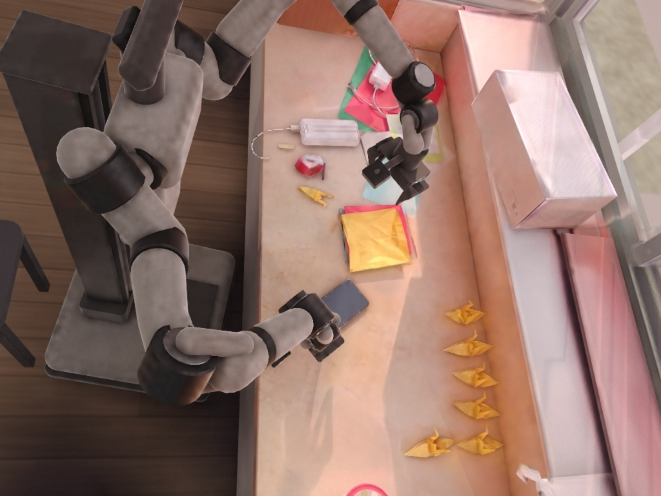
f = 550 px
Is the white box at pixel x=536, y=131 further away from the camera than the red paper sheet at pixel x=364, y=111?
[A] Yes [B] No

B

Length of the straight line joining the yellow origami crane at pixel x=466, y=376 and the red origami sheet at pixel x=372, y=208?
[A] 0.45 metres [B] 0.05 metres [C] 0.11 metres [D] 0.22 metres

A

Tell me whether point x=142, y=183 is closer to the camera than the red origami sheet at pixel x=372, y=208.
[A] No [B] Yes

B

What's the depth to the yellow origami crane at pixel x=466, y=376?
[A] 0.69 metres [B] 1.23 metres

B

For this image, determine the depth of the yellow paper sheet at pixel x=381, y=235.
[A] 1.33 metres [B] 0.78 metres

A

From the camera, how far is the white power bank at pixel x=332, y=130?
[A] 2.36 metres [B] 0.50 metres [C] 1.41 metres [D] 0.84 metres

C

